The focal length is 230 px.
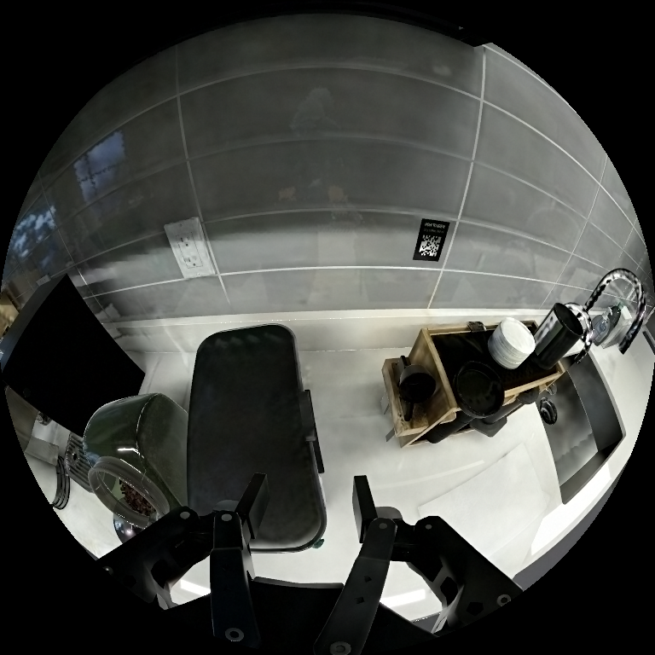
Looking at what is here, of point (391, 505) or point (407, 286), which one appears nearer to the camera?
point (391, 505)

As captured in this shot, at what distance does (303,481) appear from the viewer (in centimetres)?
15.1

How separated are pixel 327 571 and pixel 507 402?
0.379 m

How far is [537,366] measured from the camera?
0.237 metres

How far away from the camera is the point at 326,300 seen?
1.378 ft

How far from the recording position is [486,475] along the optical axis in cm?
29.3

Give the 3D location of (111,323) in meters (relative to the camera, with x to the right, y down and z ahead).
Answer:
(-0.593, -0.011, 0.421)

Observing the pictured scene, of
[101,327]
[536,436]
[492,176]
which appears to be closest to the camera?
[492,176]

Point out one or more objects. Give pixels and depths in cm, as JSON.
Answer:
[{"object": "black canister", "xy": [550, 338], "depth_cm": 20.7}, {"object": "black round lid", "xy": [479, 386], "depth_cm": 22.1}, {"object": "black coffee scoop", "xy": [409, 391], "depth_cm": 26.4}]

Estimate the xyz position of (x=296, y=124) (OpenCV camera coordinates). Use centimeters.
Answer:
(-3.8, -24.7, 19.6)

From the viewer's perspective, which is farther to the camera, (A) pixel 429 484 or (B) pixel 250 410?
(A) pixel 429 484

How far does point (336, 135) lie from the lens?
0.210m

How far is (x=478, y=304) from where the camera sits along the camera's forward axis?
44.0 centimetres

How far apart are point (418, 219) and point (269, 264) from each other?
0.247 meters

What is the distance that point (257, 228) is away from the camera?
11.96 inches

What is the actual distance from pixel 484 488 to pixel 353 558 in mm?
268

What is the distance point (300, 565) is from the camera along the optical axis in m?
0.215

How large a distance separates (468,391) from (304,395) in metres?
0.184
